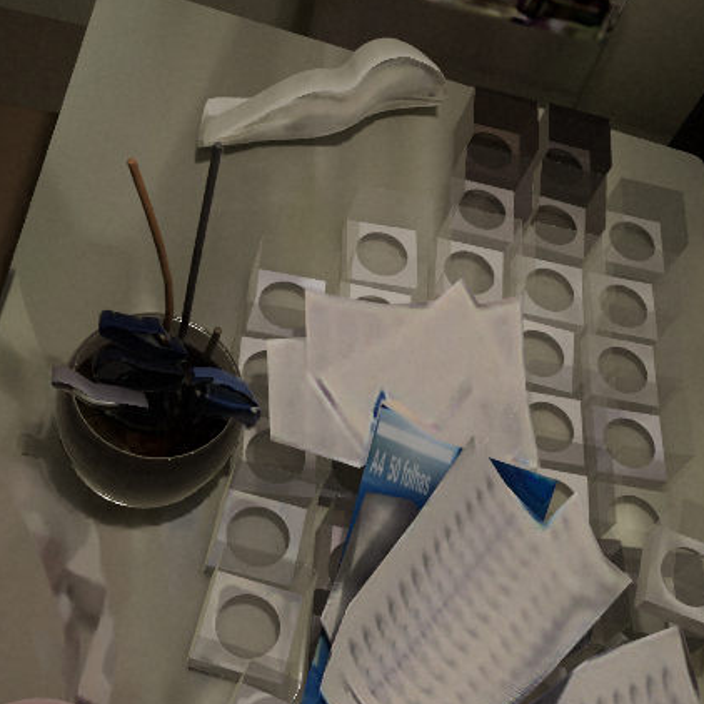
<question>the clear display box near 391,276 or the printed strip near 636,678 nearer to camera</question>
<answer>the printed strip</answer>
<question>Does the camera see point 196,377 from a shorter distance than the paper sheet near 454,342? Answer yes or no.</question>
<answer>yes</answer>
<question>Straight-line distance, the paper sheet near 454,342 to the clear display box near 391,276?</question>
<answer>approximately 0.11 meters</answer>
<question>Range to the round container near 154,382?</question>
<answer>approximately 1.16 meters</answer>
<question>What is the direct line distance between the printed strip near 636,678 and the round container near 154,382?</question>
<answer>approximately 0.55 meters</answer>
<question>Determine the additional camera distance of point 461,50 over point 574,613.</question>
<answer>approximately 0.77 meters</answer>
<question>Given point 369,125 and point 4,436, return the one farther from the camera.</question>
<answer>point 369,125</answer>
